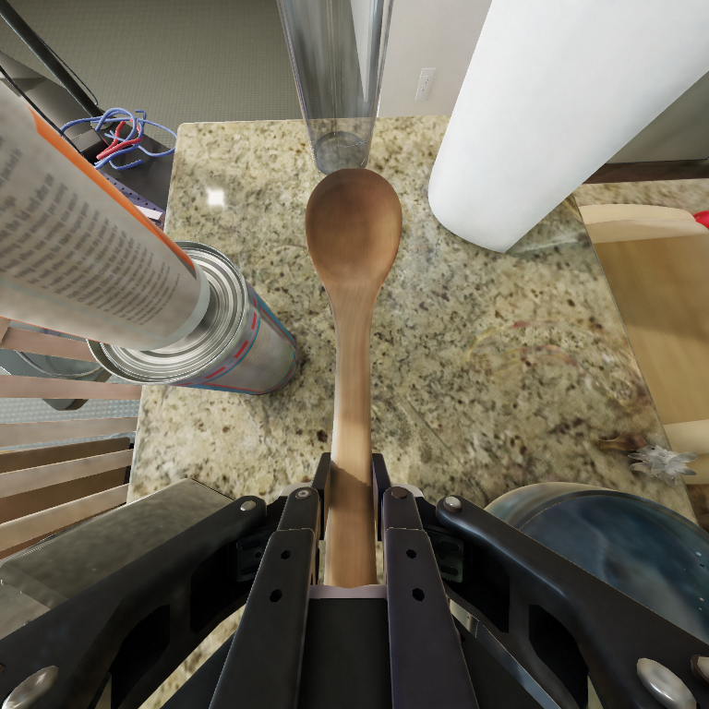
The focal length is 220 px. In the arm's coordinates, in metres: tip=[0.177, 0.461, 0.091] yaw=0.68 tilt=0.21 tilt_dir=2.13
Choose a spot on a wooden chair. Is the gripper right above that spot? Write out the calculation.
Wooden chair: pixel (22, 533)
Spot straight below the gripper: (350, 446)
Offset right in the picture ~ -0.315 m
Offset up in the picture ~ -0.084 m
Picture right, in the arm's axes = (cos(yaw), sin(yaw)) = (cos(0.68), sin(0.68)) = (0.778, 0.629)
Picture up, in the arm's axes = (-sin(yaw), cos(yaw)) = (-0.629, 0.778)
Move = offset right * picture right + offset up * picture up = -0.315 * (0.778, 0.629) + (-0.084) * (-0.629, 0.778) = (-0.192, -0.263) m
Target = tip + move = (0.177, 0.461) + (-0.192, -0.263) = (-0.015, 0.198) m
Distance to move = sqrt((-0.192)**2 + (-0.263)**2) = 0.326 m
Lined up (within 0.02 m)? 0.326 >= 0.02, so no
